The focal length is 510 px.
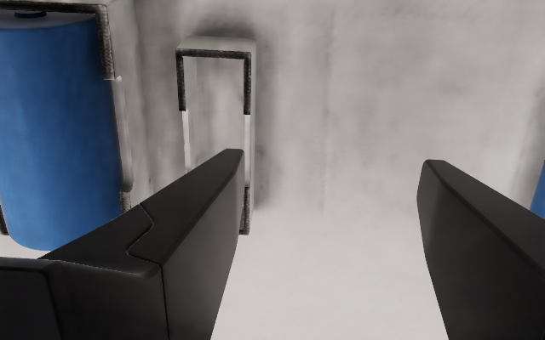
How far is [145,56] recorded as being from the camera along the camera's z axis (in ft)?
0.457

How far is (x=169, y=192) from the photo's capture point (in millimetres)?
84

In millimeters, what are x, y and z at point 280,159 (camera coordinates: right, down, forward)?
(2, -3, 152)

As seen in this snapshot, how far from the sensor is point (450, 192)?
0.091 m

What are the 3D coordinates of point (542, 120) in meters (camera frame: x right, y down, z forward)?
(0.075, -0.014, 0.140)

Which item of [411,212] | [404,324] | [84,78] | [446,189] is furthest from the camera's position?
[404,324]

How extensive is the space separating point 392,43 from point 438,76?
16 millimetres

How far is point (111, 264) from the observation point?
61 mm

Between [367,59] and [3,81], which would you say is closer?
[3,81]

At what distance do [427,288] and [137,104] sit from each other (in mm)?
111

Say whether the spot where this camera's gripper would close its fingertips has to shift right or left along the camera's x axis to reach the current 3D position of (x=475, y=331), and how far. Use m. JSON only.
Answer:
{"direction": "right", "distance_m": 0.020}

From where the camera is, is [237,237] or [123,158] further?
[123,158]

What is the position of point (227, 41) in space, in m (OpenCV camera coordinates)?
(-0.012, -0.033, 0.132)

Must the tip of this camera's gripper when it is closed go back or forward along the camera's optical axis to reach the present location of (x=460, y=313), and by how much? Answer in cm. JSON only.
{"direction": "back", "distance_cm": 2.5}

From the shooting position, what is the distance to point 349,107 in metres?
0.142

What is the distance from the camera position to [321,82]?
0.457 ft

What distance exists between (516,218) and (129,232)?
59 mm

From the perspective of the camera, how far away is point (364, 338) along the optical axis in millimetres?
184

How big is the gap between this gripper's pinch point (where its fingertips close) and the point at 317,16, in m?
0.045

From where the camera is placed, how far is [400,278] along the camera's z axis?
17.0 cm

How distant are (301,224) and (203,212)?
0.087 m

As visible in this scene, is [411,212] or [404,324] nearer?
[411,212]

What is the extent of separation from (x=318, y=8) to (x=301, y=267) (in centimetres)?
8.4

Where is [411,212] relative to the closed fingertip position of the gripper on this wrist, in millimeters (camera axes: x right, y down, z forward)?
(30, 12, 45)

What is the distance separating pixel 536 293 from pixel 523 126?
0.089m

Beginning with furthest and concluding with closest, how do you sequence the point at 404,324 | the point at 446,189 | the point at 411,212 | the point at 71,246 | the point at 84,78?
1. the point at 404,324
2. the point at 411,212
3. the point at 84,78
4. the point at 446,189
5. the point at 71,246

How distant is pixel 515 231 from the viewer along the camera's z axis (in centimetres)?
7.5
